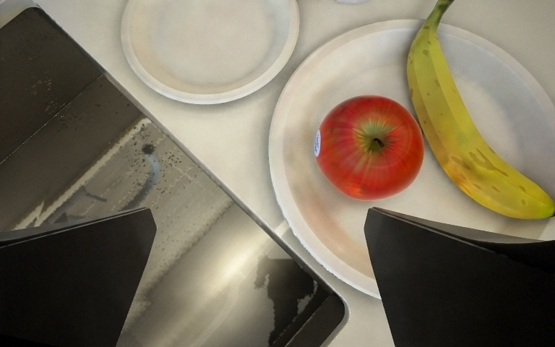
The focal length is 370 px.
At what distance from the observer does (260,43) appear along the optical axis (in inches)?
12.84

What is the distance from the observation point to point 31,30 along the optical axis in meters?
0.389

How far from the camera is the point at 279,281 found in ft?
1.443

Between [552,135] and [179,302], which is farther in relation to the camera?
[179,302]

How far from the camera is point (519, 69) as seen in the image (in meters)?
0.297

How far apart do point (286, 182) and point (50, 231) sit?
208 millimetres

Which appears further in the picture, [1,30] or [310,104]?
[1,30]

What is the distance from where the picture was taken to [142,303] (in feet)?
1.439

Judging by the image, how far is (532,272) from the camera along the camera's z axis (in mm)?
49

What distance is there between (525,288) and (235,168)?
25.9 centimetres

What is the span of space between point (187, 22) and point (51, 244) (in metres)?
0.300

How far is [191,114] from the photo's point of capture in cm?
31.2

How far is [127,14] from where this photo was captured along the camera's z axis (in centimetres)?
32.0

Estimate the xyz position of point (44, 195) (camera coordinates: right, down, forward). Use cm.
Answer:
(-29.6, 2.8, 47.2)

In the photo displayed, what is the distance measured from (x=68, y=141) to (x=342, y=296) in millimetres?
408

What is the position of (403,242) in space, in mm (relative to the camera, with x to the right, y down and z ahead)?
(32, 17, 94)

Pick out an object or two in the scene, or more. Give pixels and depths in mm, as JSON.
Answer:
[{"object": "yellow banana", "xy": [496, 182], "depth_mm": 260}, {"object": "red apple", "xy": [375, 136], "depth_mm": 240}]

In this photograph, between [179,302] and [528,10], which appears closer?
[528,10]
